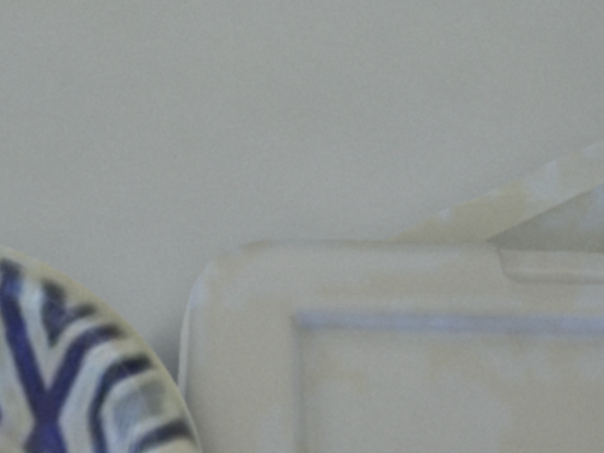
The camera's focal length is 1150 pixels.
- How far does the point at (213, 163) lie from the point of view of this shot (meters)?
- 0.358 m.
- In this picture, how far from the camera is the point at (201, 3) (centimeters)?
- 44.9 cm.
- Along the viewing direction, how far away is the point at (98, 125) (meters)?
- 0.369 m.
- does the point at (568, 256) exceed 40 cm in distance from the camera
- No.
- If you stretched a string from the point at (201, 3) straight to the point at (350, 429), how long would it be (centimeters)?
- 25.7 cm.
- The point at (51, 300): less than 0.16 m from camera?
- No.
